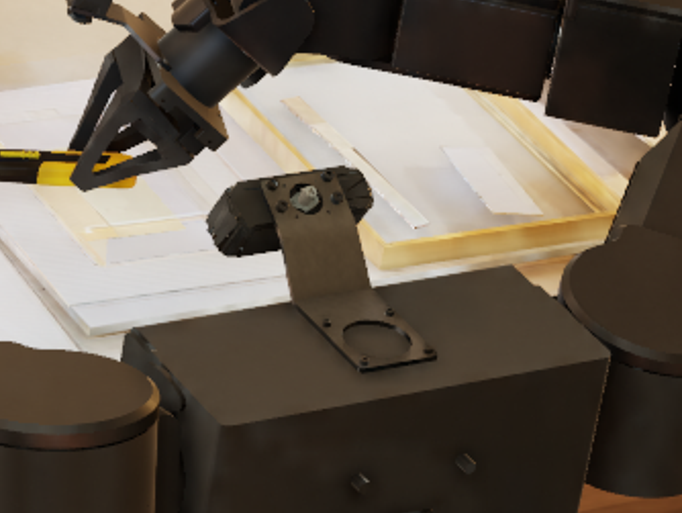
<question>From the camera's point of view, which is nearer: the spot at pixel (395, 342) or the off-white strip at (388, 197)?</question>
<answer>the spot at pixel (395, 342)</answer>
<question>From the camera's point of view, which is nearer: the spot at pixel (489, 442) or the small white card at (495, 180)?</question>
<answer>the spot at pixel (489, 442)</answer>
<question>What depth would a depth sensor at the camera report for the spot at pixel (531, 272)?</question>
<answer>~3.54 m</answer>
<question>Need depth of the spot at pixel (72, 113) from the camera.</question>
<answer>~3.62 m</answer>
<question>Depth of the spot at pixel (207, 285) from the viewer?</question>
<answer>~3.43 m</answer>
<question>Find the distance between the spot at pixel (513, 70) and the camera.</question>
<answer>~3.29 m</answer>
